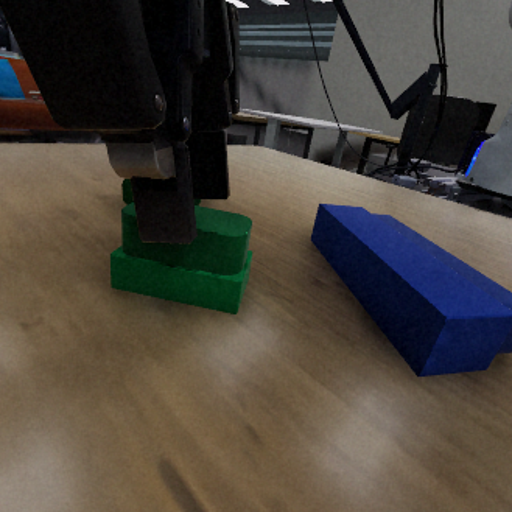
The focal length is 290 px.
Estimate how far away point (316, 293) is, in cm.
16.8
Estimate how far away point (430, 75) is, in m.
0.783
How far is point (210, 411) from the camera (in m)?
0.096
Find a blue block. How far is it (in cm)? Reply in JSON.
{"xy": [462, 326], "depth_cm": 11.5}
